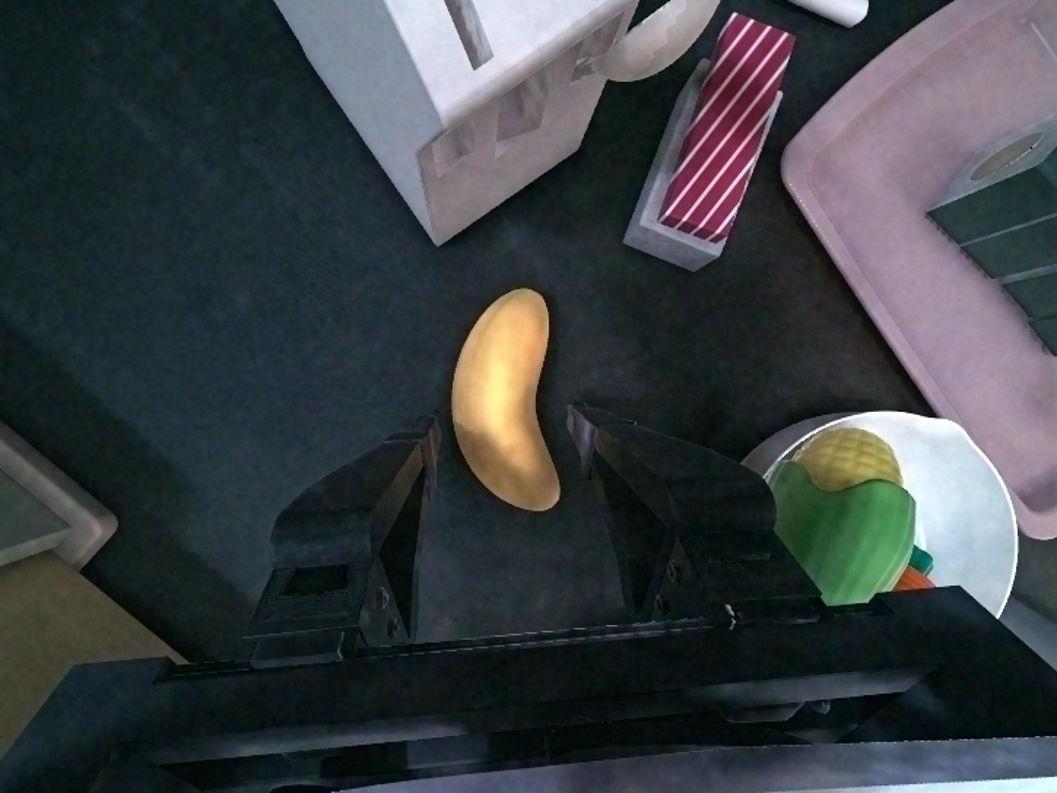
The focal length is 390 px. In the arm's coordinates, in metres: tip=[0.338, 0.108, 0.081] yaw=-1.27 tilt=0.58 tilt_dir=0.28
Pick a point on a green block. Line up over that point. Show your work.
Green block: at (978, 194)
Going straight down, the gripper lands at: (500, 413)
Offset right in the picture ≈ 0.196 m
Offset up in the picture ≈ 0.074 m
Picture right, in the arm's axes = (cos(yaw), sin(yaw)) = (cos(-1.27), sin(-1.27)) = (0.296, -0.955)
Picture up, in the arm's axes = (-sin(yaw), cos(yaw)) = (0.955, 0.296)
Move = offset right · picture right + offset up · picture up = 0.196 · (0.296, -0.955) + 0.074 · (0.955, 0.296) = (0.129, -0.165) m
Goal = tip + move = (0.338, 0.108) + (0.129, -0.165) = (0.467, -0.057) m
Distance to move = √(0.129² + (-0.165)²) = 0.209 m
Lined up before moving (within 0.02 m)? 0.209 ≥ 0.02, so no
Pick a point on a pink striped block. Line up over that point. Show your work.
Pink striped block: at (698, 173)
Going straight down, the gripper lands at: (500, 413)
Offset right in the picture ≈ 0.079 m
Offset up in the picture ≈ 0.085 m
Picture right, in the arm's axes = (cos(yaw), sin(yaw)) = (cos(-1.27), sin(-1.27)) = (0.296, -0.955)
Picture up, in the arm's axes = (-sin(yaw), cos(yaw)) = (0.955, 0.296)
Move = offset right · picture right + offset up · picture up = 0.079 · (0.296, -0.955) + 0.085 · (0.955, 0.296) = (0.105, -0.050) m
Goal = tip + move = (0.338, 0.108) + (0.105, -0.050) = (0.443, 0.058) m
Distance to move = √(0.105² + (-0.050)²) = 0.116 m
Lined up before moving (within 0.02 m)? 0.116 ≥ 0.02, so no
